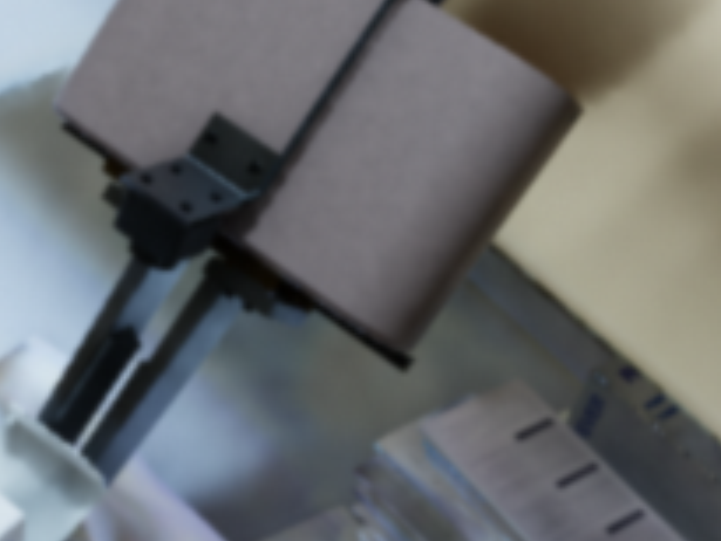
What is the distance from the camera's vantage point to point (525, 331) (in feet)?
2.78

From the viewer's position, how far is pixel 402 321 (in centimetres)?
53.3

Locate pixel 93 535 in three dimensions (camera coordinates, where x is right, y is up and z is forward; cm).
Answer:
(-10.4, -10.3, 66.8)

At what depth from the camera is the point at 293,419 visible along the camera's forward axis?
0.77 meters

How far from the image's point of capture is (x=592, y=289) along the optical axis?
597 mm

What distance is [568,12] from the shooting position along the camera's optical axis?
66.8 cm

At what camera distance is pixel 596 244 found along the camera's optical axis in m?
0.61

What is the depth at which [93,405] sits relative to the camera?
0.58 metres

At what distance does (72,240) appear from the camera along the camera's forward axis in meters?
0.82

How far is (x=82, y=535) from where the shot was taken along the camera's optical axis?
671 mm

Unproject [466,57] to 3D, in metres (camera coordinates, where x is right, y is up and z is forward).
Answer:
(0.032, 0.064, 0.525)

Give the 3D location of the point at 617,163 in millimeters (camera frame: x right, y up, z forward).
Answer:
(92, 39, 627)
